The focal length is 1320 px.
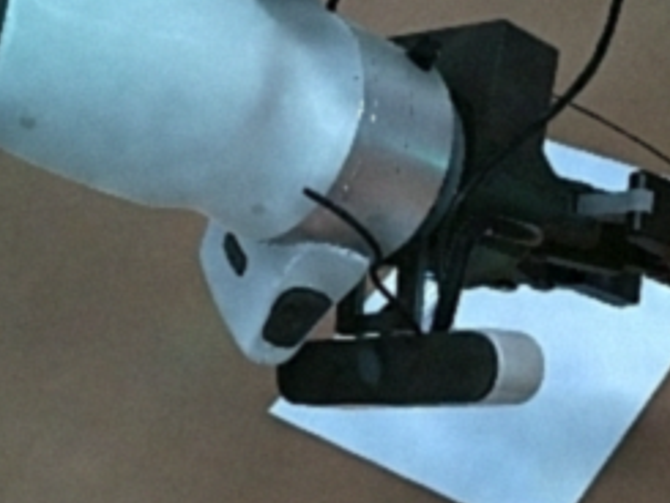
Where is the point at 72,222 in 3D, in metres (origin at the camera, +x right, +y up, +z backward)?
(-0.199, 0.021, -1.042)

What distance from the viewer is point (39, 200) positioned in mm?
1071

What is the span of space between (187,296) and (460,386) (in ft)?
1.637

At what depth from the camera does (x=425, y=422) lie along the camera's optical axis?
0.813m

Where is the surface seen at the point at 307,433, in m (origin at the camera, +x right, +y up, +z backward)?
(-0.017, -0.115, -0.834)

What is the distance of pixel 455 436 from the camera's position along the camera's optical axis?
0.799 m

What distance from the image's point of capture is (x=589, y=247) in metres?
0.561

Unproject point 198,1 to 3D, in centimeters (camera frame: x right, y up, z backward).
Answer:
(-4.1, 7.7, -42.1)

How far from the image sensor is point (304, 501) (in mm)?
796

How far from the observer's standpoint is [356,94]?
1.505 feet

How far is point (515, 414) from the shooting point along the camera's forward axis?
0.800m

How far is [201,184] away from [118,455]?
45.5 centimetres

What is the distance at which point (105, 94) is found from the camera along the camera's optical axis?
407 mm

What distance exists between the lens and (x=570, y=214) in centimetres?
53.5
